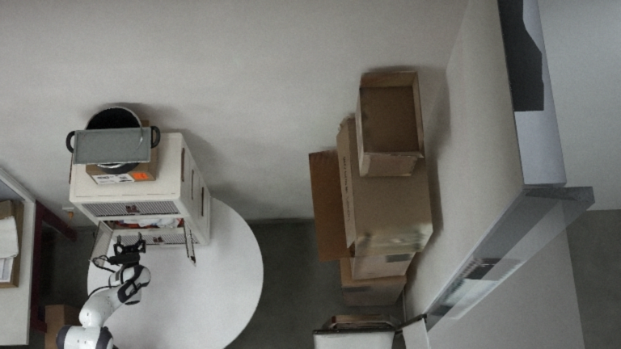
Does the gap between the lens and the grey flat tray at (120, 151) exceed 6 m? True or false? False.
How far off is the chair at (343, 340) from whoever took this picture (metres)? 3.80
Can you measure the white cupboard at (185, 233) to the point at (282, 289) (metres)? 1.32
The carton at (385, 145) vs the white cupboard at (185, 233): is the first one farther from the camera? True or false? False.
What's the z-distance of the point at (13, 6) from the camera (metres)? 2.26
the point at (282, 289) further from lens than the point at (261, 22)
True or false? True.
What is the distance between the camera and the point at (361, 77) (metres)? 2.72
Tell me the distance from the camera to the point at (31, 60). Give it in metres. 2.58
